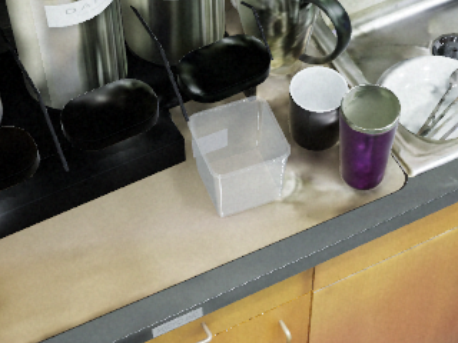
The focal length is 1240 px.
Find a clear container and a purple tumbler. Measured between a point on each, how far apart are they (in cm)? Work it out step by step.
Clear container: pixel (254, 140), depth ≈ 185.7 cm
Purple tumbler: pixel (359, 146), depth ≈ 173.7 cm
Offset across the image ≈ 15.4 cm
Depth offset = 185.7 - 173.7 = 12.0 cm
Total distance = √(offset across the image² + depth offset²) = √(15.4² + 12.0²) = 19.5 cm
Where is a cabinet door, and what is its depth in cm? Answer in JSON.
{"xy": [455, 293], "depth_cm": 222.6}
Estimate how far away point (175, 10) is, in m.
1.769
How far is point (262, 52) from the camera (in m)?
1.814
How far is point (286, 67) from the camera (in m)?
1.929
